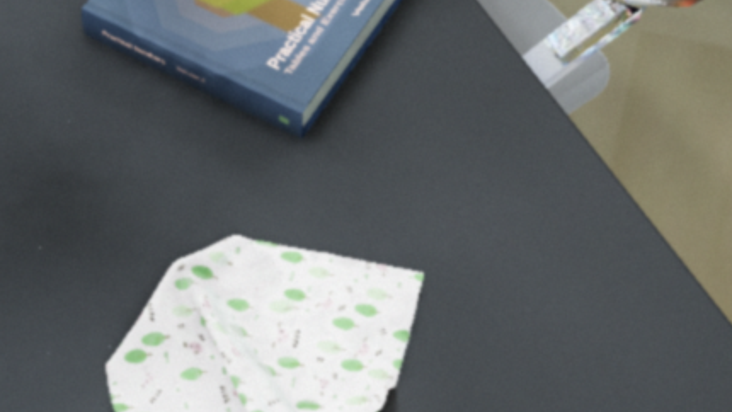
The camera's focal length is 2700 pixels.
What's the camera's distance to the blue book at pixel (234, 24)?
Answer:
approx. 8.2 ft
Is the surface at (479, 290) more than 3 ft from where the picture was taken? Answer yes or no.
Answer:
yes
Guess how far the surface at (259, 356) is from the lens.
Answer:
approx. 7.7 ft
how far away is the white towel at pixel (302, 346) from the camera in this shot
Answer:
approx. 7.7 ft
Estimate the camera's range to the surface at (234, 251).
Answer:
approx. 7.9 ft
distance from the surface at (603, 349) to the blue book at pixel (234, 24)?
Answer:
approx. 1.5 ft
